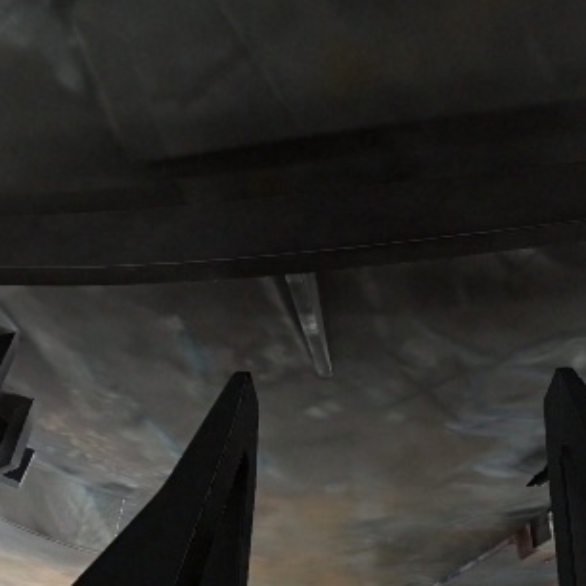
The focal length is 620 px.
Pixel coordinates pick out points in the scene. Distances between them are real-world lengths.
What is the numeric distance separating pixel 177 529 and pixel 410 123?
0.10m

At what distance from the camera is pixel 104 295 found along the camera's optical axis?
0.19 m

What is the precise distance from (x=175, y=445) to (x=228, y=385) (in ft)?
0.50

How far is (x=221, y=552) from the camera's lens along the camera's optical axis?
0.11 m

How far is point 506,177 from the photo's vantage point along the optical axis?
143 mm

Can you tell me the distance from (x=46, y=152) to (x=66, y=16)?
4.0cm

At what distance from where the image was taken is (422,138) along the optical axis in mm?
141

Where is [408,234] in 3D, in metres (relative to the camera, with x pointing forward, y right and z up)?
(0.136, 0.026, 0.013)

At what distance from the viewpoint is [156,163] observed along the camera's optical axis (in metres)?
0.15

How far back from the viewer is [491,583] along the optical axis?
14.31 inches

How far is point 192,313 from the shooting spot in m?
0.19

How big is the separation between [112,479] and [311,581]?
0.529 ft

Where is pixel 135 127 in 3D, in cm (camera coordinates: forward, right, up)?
(14.6, -3.9, 3.9)

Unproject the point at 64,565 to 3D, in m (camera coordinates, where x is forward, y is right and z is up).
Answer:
(0.423, -0.173, -0.209)

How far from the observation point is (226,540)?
0.372 ft

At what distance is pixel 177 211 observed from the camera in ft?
0.53
